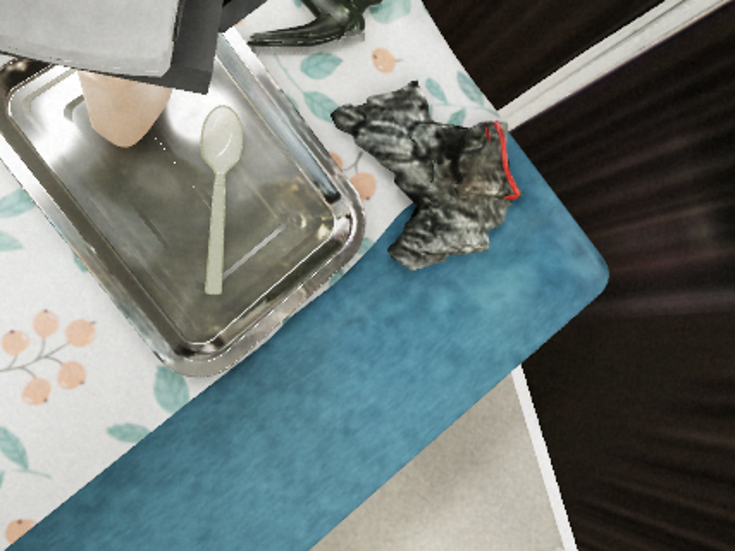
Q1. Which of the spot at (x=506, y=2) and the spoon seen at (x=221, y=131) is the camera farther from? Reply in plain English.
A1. Farther: the spot at (x=506, y=2)

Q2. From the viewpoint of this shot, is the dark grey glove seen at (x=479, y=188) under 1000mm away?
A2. Yes.

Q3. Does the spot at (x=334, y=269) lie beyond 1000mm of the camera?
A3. No.

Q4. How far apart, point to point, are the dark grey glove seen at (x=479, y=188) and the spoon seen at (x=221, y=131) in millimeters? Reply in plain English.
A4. Around 200mm, point to point.

